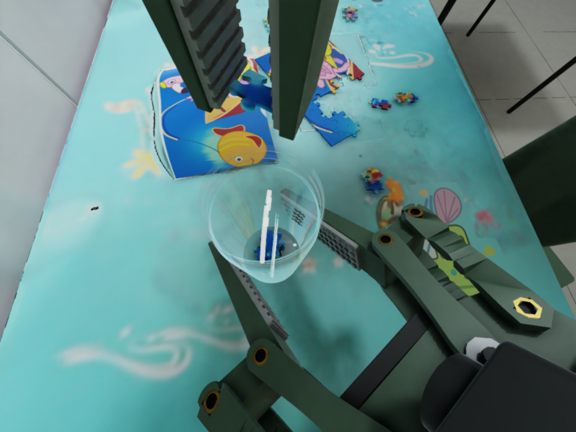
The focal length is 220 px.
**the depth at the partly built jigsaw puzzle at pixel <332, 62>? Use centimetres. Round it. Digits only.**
27

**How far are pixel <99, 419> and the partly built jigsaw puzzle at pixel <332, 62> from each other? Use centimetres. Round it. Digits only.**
40

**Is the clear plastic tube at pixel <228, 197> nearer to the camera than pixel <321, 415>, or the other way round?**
pixel <321, 415>

